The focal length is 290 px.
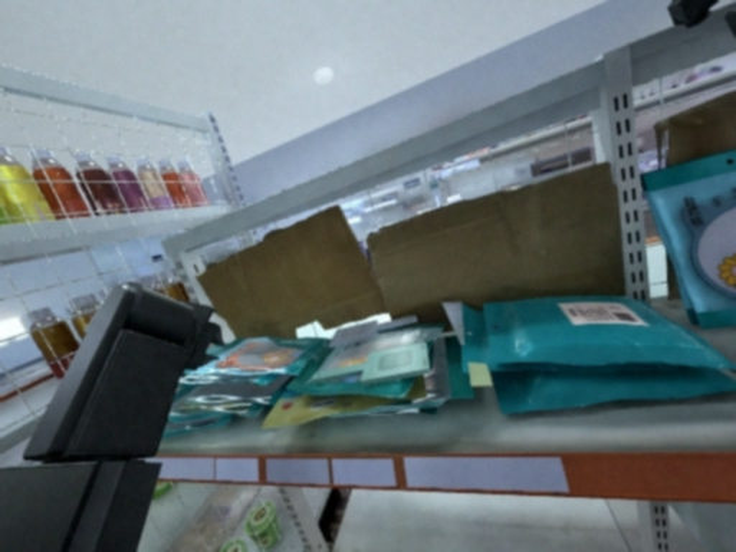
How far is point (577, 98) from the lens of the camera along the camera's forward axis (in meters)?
0.430

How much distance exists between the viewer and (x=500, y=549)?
34.58 inches

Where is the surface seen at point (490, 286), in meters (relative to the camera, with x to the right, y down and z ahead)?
(0.225, 0.020, 0.527)

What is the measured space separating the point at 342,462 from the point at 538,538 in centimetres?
95.5

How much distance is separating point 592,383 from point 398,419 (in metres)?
0.240

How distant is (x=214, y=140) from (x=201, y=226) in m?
0.490

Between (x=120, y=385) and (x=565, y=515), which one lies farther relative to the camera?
(x=565, y=515)

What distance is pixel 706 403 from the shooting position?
0.960 feet

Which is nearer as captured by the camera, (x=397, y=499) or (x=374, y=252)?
(x=374, y=252)

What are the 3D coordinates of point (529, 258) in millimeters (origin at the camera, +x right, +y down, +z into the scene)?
(278, -31, 495)

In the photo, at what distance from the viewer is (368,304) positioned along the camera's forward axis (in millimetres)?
621

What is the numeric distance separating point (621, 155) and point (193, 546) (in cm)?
204.1

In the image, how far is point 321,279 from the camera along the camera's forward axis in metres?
0.626

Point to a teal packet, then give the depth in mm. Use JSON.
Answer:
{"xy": [250, 351], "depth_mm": 589}

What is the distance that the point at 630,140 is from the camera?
1.354 feet

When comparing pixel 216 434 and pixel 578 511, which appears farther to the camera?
pixel 578 511

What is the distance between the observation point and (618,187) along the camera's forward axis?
1.419 feet

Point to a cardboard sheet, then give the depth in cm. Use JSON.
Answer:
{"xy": [291, 275], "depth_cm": 64.0}

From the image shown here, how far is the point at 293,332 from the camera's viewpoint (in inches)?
27.53
